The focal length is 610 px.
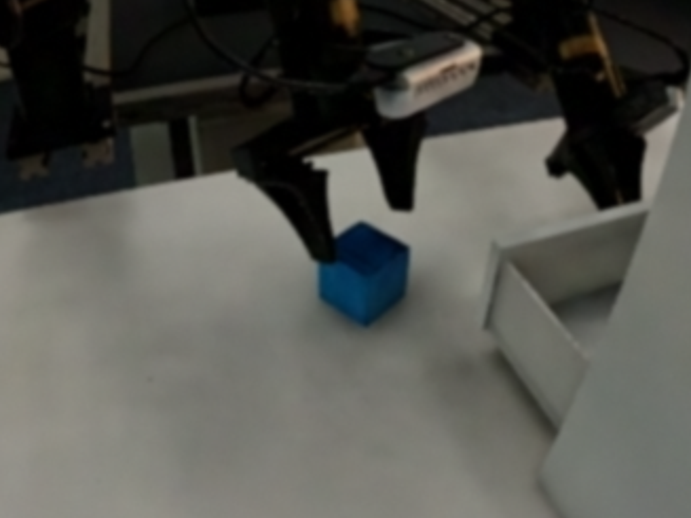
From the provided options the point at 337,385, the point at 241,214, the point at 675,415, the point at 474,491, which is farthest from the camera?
the point at 241,214

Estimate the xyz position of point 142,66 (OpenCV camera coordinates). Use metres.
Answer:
(-0.275, -0.255, 0.760)

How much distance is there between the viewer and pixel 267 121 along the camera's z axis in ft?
3.15

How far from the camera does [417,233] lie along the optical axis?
546 mm

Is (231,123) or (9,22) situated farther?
(231,123)

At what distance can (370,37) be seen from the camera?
0.37 m

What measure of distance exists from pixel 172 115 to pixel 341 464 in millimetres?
455

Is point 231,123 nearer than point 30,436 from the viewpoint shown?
No

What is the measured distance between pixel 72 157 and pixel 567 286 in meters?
2.08

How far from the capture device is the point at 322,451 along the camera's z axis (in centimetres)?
37.2

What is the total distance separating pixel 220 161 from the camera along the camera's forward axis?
0.98 m

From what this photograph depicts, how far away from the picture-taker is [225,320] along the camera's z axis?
1.503 feet

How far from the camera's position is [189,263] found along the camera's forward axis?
1.666 ft

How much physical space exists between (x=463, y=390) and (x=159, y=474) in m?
0.21

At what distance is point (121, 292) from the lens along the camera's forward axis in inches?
18.75

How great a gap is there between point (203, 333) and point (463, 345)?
193mm

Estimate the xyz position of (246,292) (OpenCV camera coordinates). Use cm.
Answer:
(-7.9, 2.7, 48.2)
